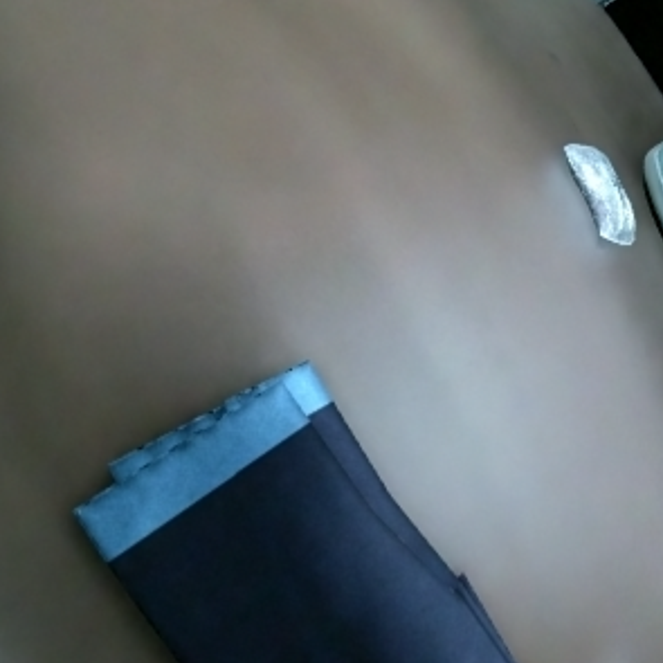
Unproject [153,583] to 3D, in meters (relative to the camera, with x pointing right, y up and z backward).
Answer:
(-0.072, -0.099, -0.207)

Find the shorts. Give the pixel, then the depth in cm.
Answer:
(266, 580), 23.3 cm

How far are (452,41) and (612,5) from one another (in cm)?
89.7

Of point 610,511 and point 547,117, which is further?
point 547,117

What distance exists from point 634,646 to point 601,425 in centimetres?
19.0

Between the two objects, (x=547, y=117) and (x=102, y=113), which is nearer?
(x=102, y=113)

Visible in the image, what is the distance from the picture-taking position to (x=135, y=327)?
254mm

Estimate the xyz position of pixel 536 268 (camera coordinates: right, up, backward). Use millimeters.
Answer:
(171, 54, -460)

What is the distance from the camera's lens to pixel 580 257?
0.518 metres

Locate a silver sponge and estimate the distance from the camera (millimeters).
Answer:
(605,198), 554 millimeters

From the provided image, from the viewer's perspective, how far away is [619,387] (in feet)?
1.563

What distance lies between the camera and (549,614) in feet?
1.086

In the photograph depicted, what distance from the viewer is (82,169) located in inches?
10.44

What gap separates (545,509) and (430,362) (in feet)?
0.439

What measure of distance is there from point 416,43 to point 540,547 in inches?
17.56

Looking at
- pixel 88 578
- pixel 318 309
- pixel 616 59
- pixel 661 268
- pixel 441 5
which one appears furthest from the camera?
pixel 616 59

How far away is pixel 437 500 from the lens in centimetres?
31.4

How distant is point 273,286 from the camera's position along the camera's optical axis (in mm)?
305

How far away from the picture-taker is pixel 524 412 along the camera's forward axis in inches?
15.15
